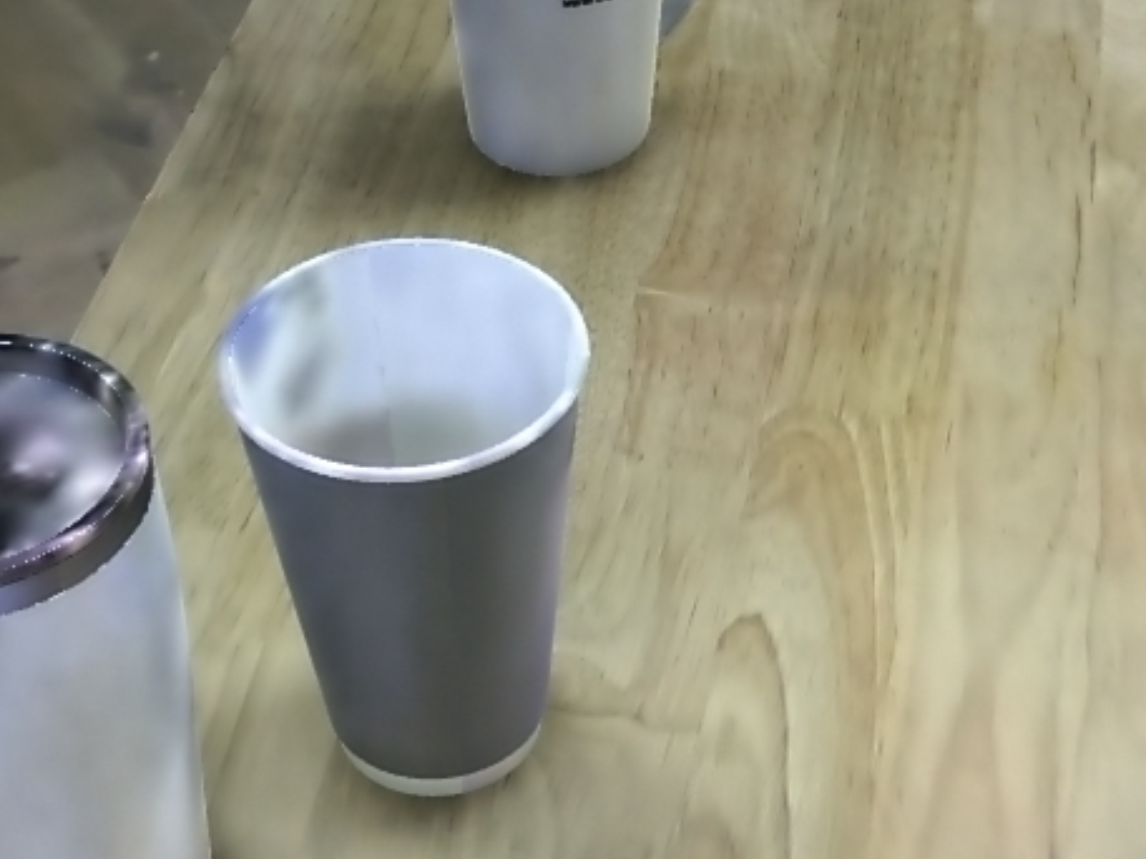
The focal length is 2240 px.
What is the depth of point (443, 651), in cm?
57.4
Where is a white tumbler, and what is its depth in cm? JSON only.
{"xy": [66, 827], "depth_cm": 53.5}
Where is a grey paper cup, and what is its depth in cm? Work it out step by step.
Location: (438, 659)
Edge pixels: (365, 244), (532, 746)
Apparent size = √((532 - 365)² + (746 - 244)²) = 529 px
Actual size ≈ 14.6 cm
Depth = focal length × actual size / apparent size = 2240 × 14.6 / 529 = 61.8 cm
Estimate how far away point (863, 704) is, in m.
0.645
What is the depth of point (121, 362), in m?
0.765
